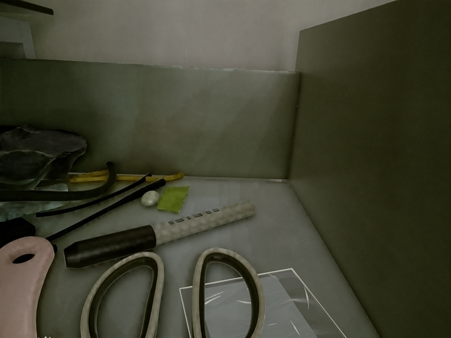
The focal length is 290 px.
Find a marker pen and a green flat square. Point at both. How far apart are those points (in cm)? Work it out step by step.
Marker pen: pixel (245, 210), depth: about 21.5 cm
Green flat square: pixel (177, 197), depth: about 24.1 cm
Offset in the image plane: about 5.5 cm
Depth offset = 24.1 - 21.5 = 2.6 cm
Distance = sqrt(offset in the image plane^2 + depth offset^2) = sqrt(5.5^2 + 2.6^2) = 6.1 cm
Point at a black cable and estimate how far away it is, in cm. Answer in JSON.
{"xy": [90, 194], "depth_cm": 21.5}
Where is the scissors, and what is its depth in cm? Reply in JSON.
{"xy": [152, 302], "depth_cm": 12.6}
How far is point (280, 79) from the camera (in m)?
0.259
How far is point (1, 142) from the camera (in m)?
0.223
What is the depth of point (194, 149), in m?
0.280
